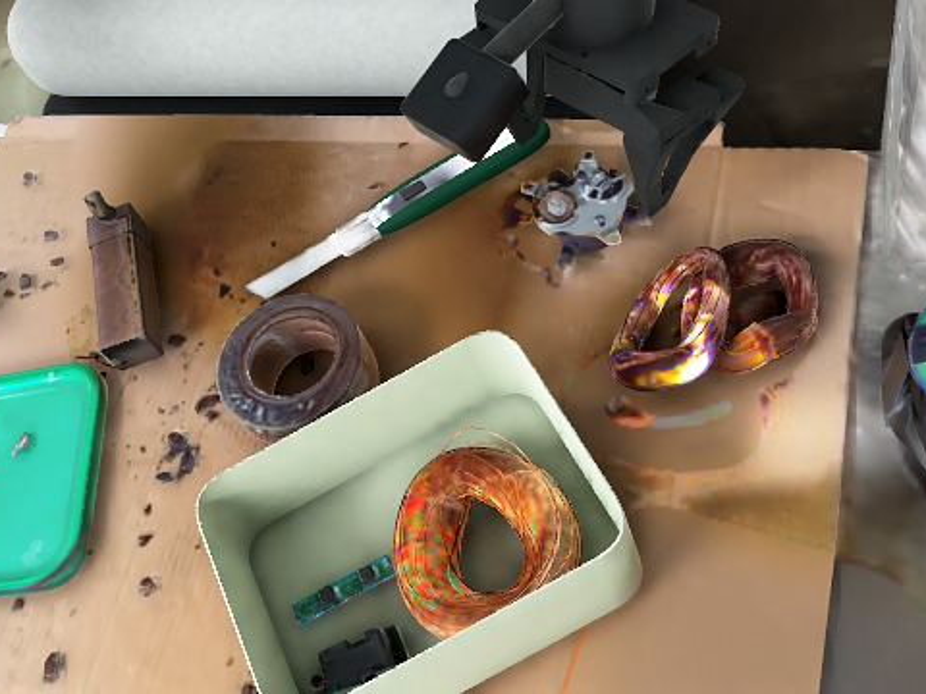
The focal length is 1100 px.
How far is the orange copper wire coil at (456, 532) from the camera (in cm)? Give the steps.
Physical span ~ 8.9 cm
Edge pixels: (393, 567), (554, 480)
Span in pixels = sqrt((554 - 393)**2 + (567 - 480)**2) = 183 px
Distance from the camera = focal length * physical span / span in pixels = 1100 * 8.9 / 183 = 53.5 cm
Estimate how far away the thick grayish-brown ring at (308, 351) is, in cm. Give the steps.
Physical span ~ 8.4 cm
Edge pixels: (222, 399), (356, 325)
Span in pixels = sqrt((356 - 222)**2 + (399 - 325)**2) = 153 px
Distance from the camera = focal length * physical span / span in pixels = 1100 * 8.4 / 153 = 60.4 cm
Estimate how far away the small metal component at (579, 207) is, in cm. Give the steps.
Physical span ~ 5.9 cm
Edge pixels: (542, 229), (630, 179)
Span in pixels = sqrt((630 - 542)**2 + (229 - 179)**2) = 101 px
Distance from the camera = focal length * physical span / span in pixels = 1100 * 5.9 / 101 = 64.3 cm
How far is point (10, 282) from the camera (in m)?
0.75
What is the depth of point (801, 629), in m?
0.49
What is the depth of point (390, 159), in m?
0.71
